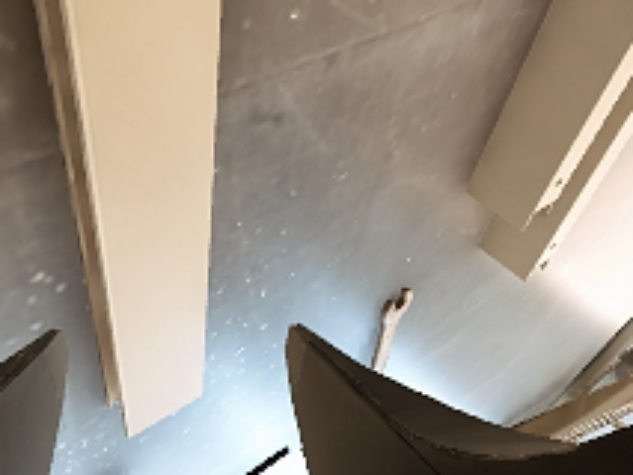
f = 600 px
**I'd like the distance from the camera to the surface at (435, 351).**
About 22.2in.

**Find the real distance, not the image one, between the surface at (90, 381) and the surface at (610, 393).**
About 65.1in.

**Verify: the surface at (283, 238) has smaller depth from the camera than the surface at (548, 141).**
Yes.

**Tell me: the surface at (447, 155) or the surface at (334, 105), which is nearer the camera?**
The surface at (334, 105).

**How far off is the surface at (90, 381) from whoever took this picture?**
About 8.9in.

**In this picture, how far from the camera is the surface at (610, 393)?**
About 65.3in.

